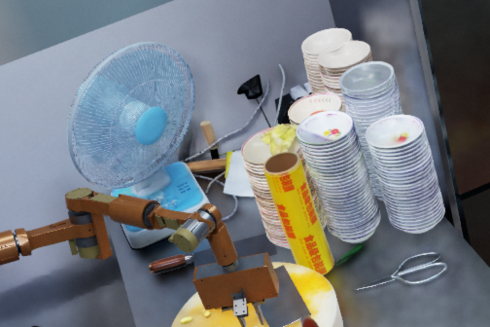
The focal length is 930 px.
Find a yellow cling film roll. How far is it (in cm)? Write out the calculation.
Position in the image: (294, 211)
Edges: (280, 221), (315, 209)
Span in the image = √((315 − 280)² + (221 − 209)²) = 37 px
True span ≈ 8.5 cm
Distance = focal length × true span / span in the image = 930 × 8.5 / 37 = 213.6 cm
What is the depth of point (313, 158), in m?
2.064
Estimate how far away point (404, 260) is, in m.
2.145
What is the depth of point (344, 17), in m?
2.513
